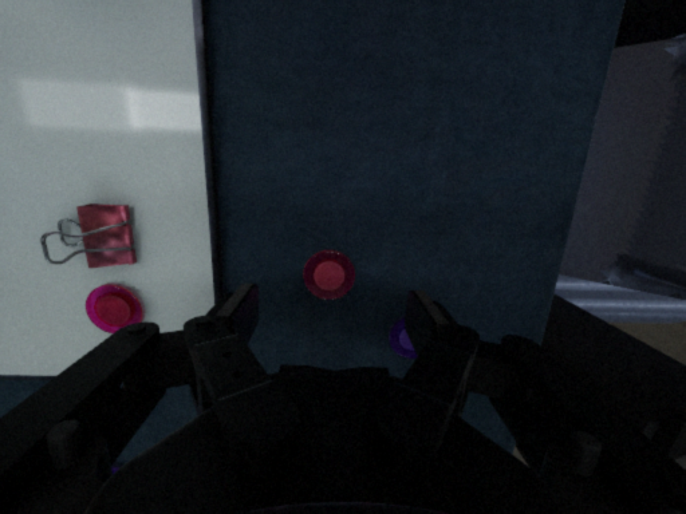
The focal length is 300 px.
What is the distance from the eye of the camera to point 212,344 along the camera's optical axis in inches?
3.24

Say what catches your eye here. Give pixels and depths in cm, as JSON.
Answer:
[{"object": "pink binder clip", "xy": [109, 250], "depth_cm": 15.9}]

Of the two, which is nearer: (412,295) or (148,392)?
(148,392)

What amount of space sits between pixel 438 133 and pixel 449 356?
12.7 cm

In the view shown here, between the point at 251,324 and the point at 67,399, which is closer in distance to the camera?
the point at 67,399

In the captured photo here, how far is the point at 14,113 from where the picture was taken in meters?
0.15

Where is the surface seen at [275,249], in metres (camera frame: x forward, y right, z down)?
(0.178, -0.040, -0.004)

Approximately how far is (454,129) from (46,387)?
0.19m

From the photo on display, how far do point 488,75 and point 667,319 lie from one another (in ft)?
2.44

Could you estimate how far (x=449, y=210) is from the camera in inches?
6.93

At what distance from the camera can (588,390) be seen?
0.264ft

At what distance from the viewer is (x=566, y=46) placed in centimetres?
15.5

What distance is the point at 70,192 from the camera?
15.9 cm

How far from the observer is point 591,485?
0.206 feet

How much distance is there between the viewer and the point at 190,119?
152 millimetres

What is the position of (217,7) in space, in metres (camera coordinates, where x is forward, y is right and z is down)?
(0.145, -0.060, -0.119)

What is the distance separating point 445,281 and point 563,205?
8.1 cm

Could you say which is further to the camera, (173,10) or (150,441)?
(150,441)
